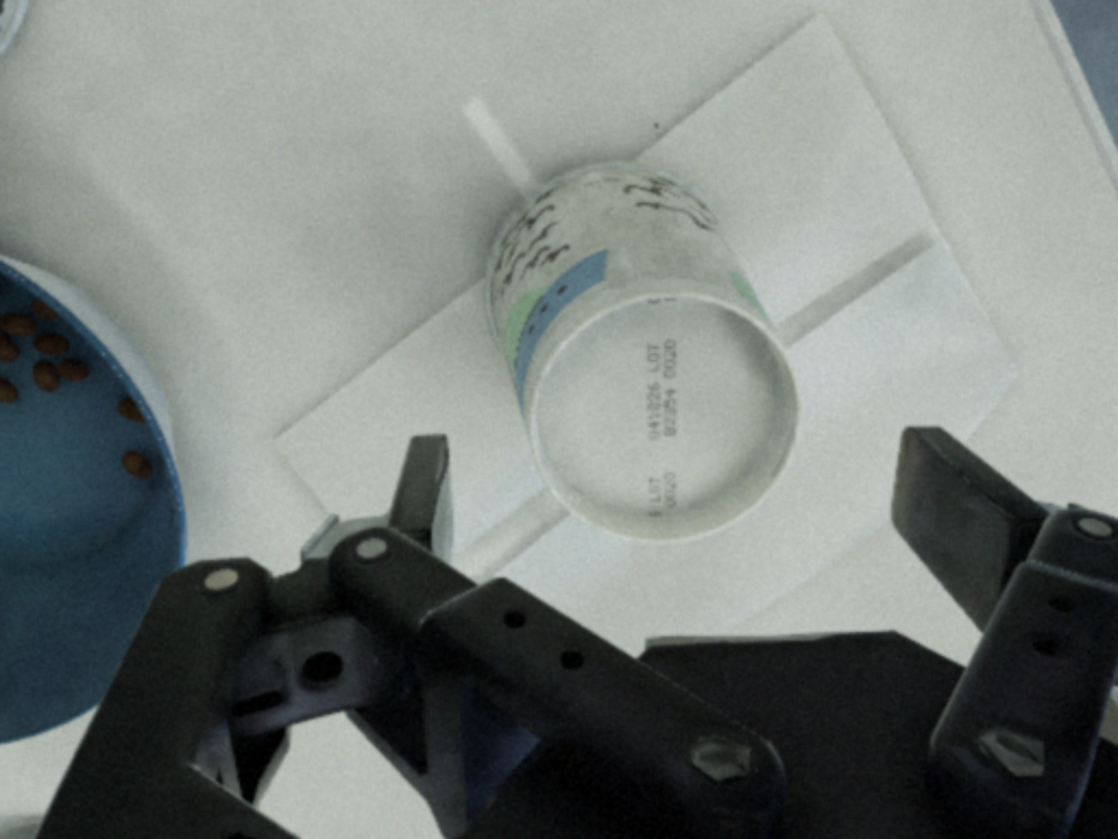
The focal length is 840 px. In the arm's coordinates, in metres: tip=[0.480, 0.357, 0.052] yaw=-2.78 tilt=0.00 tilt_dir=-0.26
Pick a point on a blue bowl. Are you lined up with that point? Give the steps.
Blue bowl: pixel (20, 639)
Where the gripper would land: (652, 408)
Error right in the picture ≈ -0.206 m
Error up in the picture ≈ -0.113 m
Picture right, in the arm's axes = (cos(yaw), sin(yaw)) = (cos(-2.78), sin(-2.78)) = (-0.935, -0.354)
Picture up, in the arm's axes = (-sin(yaw), cos(yaw)) = (0.354, -0.935)
Move = error right * picture right + error up * picture up = -0.206 * (-0.935, -0.354) + (-0.113) * (0.354, -0.935) = (0.153, 0.179) m
Target = tip + move = (0.480, 0.357) + (0.153, 0.179) = (0.633, 0.536) m
Distance to move = sqrt(0.153^2 + 0.179^2) = 0.235 m
Lined up (within 0.02 m)? 0.235 >= 0.02, so no
